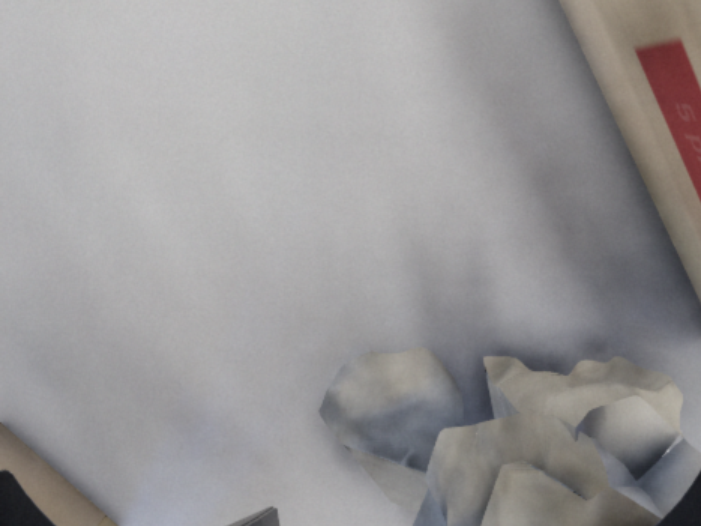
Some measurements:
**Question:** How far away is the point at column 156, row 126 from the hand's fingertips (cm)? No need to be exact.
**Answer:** 15

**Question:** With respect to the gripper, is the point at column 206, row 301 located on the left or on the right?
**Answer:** left

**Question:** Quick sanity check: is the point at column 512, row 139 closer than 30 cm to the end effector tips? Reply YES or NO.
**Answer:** YES

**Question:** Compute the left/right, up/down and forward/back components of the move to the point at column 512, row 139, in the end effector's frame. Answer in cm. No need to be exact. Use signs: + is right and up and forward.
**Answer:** [4, 13, 1]

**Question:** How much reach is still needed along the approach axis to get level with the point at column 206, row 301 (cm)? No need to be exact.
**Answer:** 2

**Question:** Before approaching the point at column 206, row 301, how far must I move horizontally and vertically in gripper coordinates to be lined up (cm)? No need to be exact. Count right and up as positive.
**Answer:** [-6, 7]

